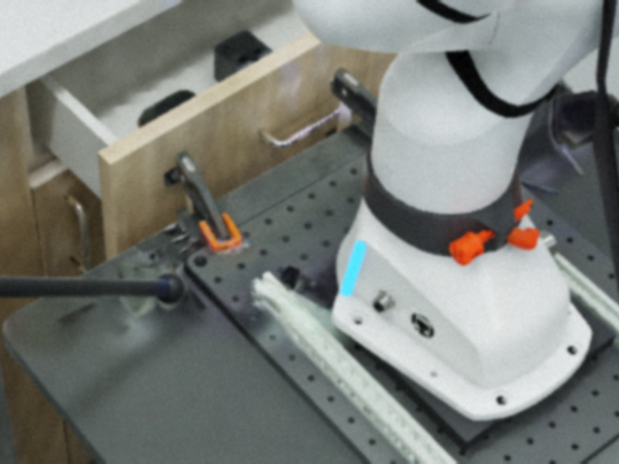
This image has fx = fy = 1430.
closest to cam between point (210, 36) and point (353, 332)? Reply in plain English.

When point (210, 36) and point (353, 332) are compared by distance to the camera, the closer is point (353, 332).

Range to point (178, 419), in cm? Reply in plain English.

The picture puts point (178, 419) at a depth of 116 cm.

Relative to the camera, is point (455, 28) nearer than point (545, 176)? Yes or no?

Yes

Give me the depth of point (476, 297). Report lengths in cm. Reply in plain English.

The distance from the camera to point (476, 297) is 109 cm.

In three-dimensional space, how far apart are point (455, 28) and point (545, 176), in cm? Reply in plain English.

The distance of point (455, 28) from point (545, 176) is about 47 cm.

Estimate the camera's range to point (268, 149). Report lengths in cm. Reply in plain English.

The picture puts point (268, 149) at a depth of 141 cm.

